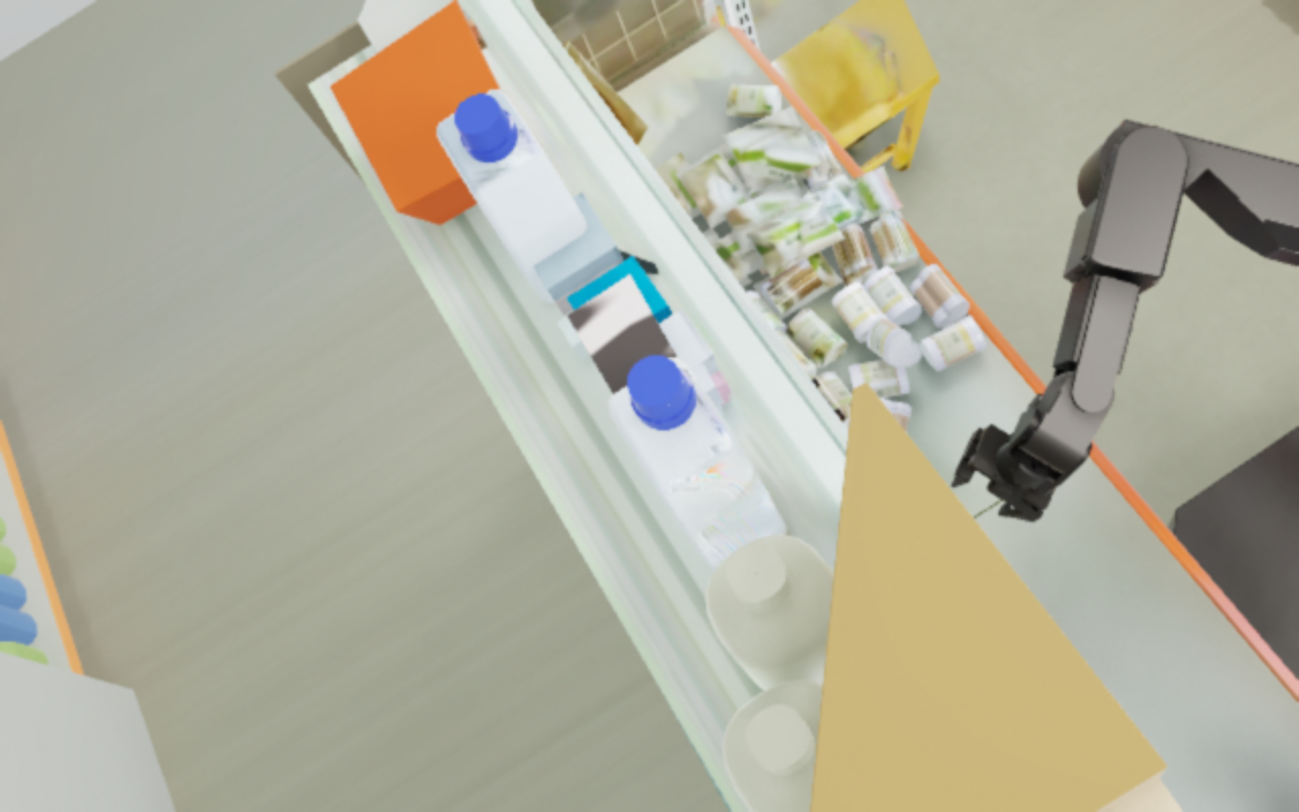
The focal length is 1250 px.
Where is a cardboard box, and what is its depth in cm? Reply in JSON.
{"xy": [956, 713], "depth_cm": 87.5}
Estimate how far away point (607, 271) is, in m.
1.41
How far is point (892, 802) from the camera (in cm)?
86.3
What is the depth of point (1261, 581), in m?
2.19
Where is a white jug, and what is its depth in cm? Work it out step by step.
Location: (480, 149)
Endpoints: (463, 101), (557, 251)
Apparent span = sqrt((557 - 463)^2 + (251 - 101)^2) = 177 px
Actual span ≈ 18.8 cm
Depth = focal length * actual span / apparent span = 1250 * 18.8 / 177 = 132.8 cm
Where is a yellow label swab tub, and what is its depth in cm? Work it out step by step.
Location: (938, 352)
Endpoints: (925, 357), (972, 334)
Apparent span = sqrt((972 - 925)^2 + (357 - 334)^2) = 52 px
Actual span ≈ 6.9 cm
Depth = focal length * actual span / apparent span = 1250 * 6.9 / 52 = 165.9 cm
